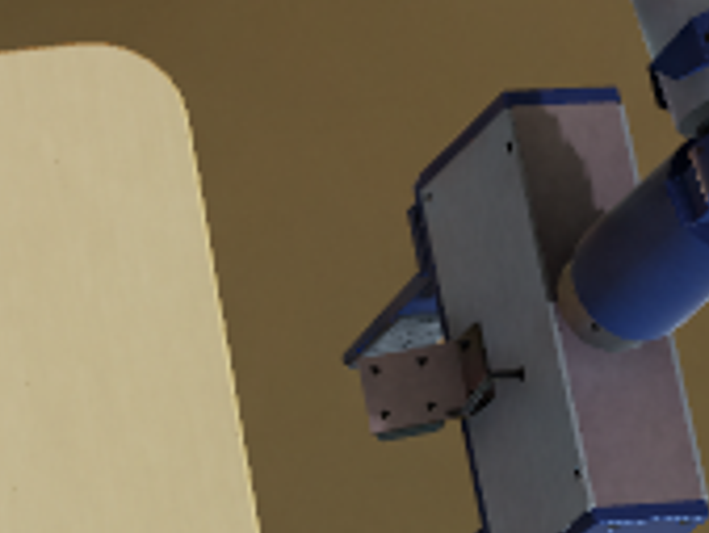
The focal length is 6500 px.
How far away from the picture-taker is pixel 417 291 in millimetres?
2262

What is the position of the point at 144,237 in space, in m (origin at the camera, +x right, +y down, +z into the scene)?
(-0.078, -0.011, 2.436)

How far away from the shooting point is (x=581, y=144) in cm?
217.5

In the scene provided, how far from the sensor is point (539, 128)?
2.172 metres

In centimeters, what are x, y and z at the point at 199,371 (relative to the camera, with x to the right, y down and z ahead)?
(-5.8, 3.9, 242.0)

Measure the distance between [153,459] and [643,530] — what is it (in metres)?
0.317

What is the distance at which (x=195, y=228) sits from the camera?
243.7 centimetres

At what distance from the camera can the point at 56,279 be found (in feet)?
7.974

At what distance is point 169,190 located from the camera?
2442 mm

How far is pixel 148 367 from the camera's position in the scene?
2420 mm

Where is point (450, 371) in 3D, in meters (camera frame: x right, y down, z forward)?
(0.033, 0.036, 2.207)

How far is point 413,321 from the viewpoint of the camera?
2.283m

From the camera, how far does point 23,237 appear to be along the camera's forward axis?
243.5 cm

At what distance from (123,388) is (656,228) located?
0.393 m
